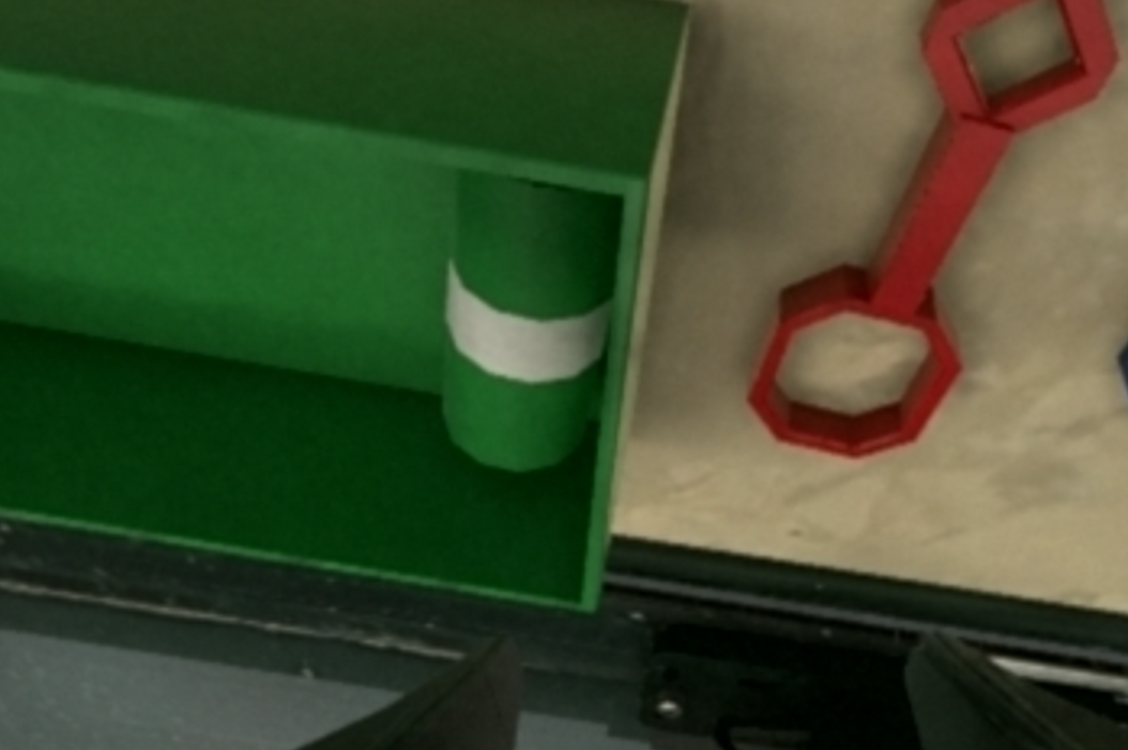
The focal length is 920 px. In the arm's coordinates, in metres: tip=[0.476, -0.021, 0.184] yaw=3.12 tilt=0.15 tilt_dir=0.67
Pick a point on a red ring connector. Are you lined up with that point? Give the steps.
Red ring connector: at (971, 163)
Going straight down, the gripper lands at: (748, 196)
Error right in the image ≈ 0.049 m
Error up in the image ≈ 0.019 m
Image right, in the arm's axes = (cos(yaw), sin(yaw)) = (cos(3.12), sin(3.12)) = (-1.000, 0.022)
Image up, in the arm's axes = (-sin(yaw), cos(yaw)) = (-0.022, -1.000)
Move = error right * image right + error up * image up = 0.049 * (-1.000, 0.022) + 0.019 * (-0.022, -1.000) = (-0.049, -0.018) m
New position = tip + move = (0.476, -0.021) + (-0.049, -0.018) = (0.427, -0.039) m
Distance to move = sqrt((-0.049)^2 + (-0.018)^2) = 0.052 m
Lined up (within 0.02 m)? 0.052 >= 0.02, so no
